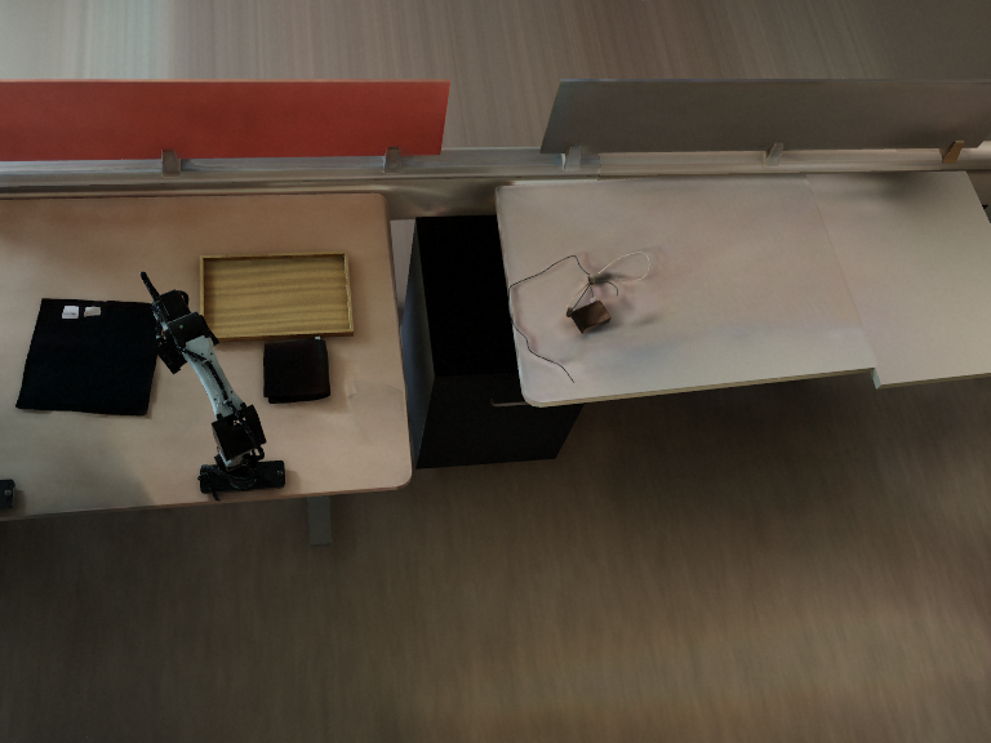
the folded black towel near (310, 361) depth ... 258 cm
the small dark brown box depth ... 274 cm
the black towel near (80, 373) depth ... 250 cm
